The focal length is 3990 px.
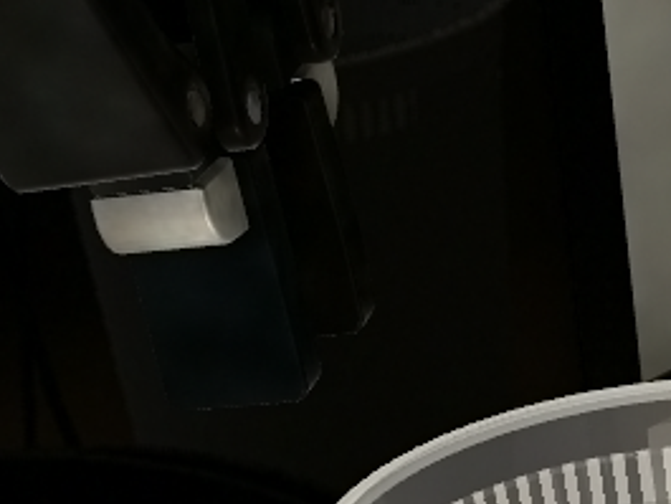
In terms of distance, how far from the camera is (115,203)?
0.535 metres

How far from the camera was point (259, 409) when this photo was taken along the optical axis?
760mm

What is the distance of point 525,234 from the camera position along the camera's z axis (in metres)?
0.761

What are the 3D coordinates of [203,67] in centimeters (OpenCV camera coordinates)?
(-1.7, -2.5, 53.0)

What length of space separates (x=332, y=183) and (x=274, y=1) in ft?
0.089

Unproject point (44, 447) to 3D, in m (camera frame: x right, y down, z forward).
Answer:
(-0.055, 0.037, 0.753)

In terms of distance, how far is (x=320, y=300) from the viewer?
22.56 inches

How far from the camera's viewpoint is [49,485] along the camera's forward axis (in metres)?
0.756

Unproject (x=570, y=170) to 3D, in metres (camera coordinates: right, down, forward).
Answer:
(0.045, -0.015, 0.757)

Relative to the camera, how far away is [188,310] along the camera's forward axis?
55.2 centimetres

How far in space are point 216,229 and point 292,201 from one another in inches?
1.43

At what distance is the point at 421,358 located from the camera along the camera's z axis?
0.764 meters

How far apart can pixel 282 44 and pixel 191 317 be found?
0.136 feet

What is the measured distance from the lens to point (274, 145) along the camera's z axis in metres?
0.565

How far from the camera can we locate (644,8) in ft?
3.353
